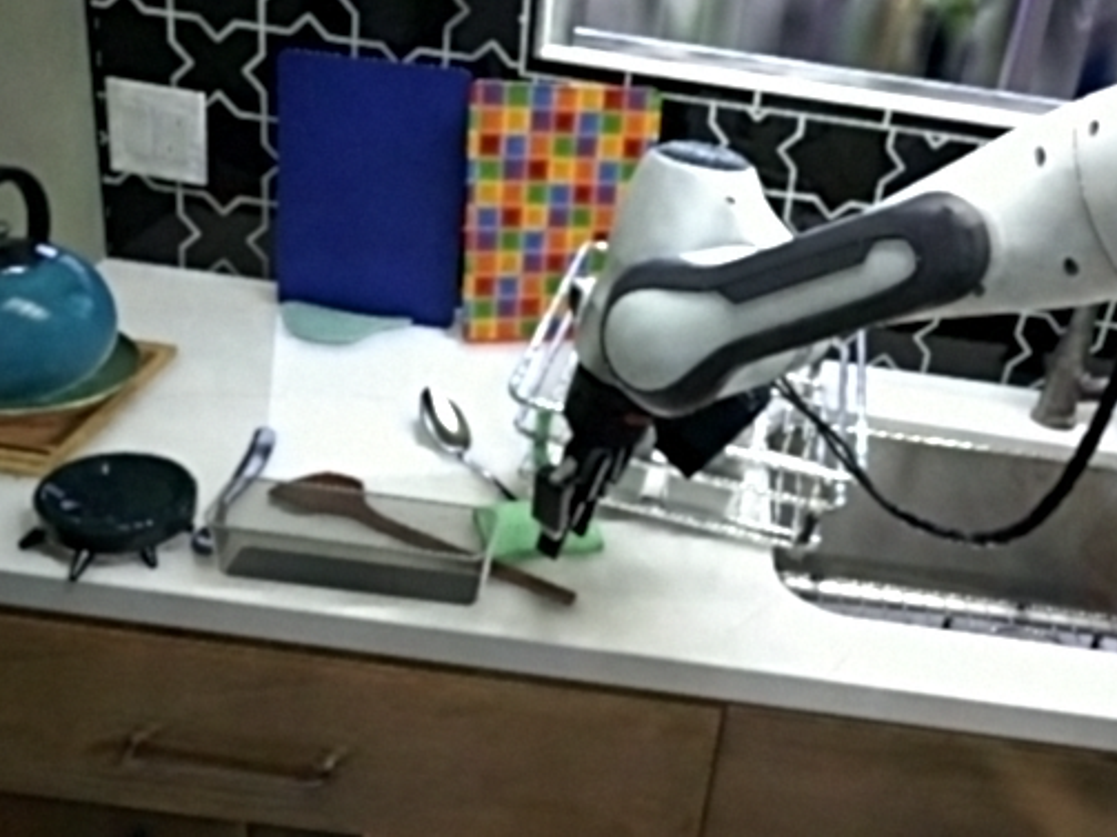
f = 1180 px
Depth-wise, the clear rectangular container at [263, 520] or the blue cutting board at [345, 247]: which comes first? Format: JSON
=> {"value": "clear rectangular container"}
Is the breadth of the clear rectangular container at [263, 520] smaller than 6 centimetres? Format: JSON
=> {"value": false}
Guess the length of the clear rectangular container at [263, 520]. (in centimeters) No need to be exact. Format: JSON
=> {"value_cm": 23}
